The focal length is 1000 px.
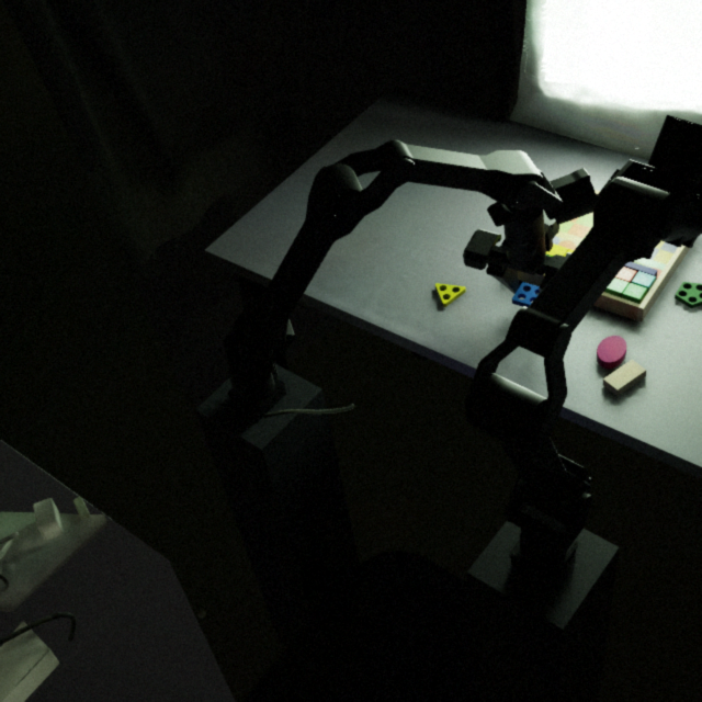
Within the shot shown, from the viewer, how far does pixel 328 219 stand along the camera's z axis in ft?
4.198

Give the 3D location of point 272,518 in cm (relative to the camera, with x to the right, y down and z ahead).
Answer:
(-12.7, 27.1, 161.6)

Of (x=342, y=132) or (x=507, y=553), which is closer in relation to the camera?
(x=507, y=553)

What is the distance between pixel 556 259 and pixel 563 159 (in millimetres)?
434

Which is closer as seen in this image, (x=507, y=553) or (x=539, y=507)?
(x=539, y=507)

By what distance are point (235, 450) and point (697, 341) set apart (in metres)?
0.719

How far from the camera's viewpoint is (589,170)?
5.945 feet

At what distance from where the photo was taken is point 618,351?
148.4 cm

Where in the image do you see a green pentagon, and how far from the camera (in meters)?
(690, 294), 1.555 meters

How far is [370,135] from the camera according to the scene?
1.971 metres

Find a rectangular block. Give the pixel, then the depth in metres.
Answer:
[620,384], 1.440 metres

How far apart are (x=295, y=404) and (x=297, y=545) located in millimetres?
288

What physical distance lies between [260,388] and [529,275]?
0.481 m

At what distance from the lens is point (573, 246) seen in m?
1.668

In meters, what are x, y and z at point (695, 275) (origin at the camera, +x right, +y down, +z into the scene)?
(0.552, -0.120, 1.594)

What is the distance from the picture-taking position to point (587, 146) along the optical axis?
6.110 ft

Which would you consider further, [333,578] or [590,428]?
[333,578]

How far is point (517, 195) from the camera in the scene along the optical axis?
1.332 metres

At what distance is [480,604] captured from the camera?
1316mm

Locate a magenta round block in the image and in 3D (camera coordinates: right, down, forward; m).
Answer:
(610, 350), at (0.388, -0.001, 1.488)
